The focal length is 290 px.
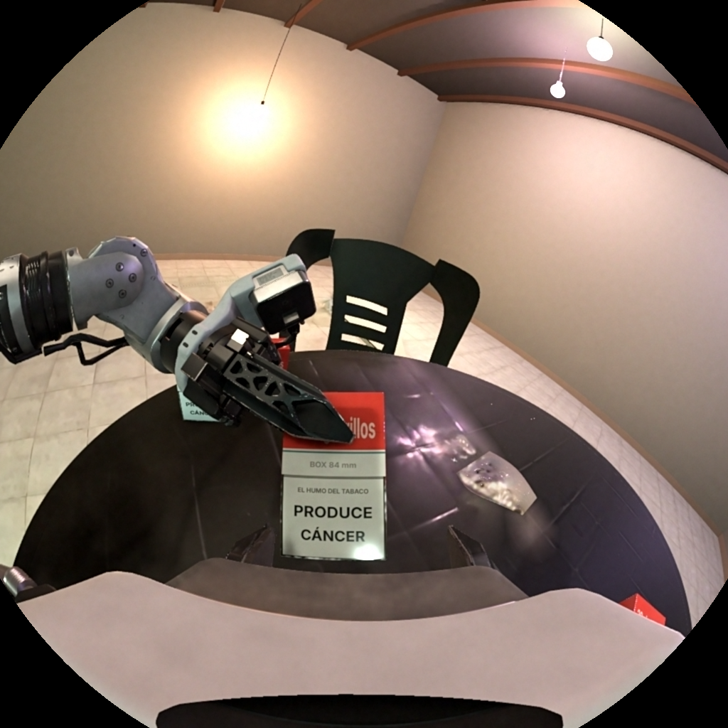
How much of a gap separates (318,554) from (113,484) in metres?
0.233

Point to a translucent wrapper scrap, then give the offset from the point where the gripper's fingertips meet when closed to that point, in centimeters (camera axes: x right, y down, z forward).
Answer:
(512, 486), offset (20.0, 8.6, 21.2)

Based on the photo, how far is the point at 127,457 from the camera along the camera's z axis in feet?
0.731

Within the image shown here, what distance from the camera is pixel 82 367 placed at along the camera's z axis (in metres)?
1.113

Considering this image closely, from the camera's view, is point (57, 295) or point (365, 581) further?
point (57, 295)

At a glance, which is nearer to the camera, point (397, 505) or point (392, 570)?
point (392, 570)

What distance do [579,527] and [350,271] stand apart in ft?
2.468

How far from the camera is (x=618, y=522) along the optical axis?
0.985 feet

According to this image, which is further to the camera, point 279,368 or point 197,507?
point 197,507

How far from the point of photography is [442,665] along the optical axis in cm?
1.0

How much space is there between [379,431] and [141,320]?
17.8cm

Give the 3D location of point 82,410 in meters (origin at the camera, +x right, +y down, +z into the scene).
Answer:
(-1.347, 0.223, 0.919)

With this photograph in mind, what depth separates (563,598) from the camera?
0.013 m

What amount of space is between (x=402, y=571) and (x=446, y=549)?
0.187 feet

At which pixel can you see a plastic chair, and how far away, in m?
[388,285], 0.779 m

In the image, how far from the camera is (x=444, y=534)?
10.30 inches

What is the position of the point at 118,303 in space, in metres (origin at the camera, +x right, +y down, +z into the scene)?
(-0.164, -0.041, 0.143)

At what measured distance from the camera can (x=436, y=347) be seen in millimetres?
799

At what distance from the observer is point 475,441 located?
1.323 feet
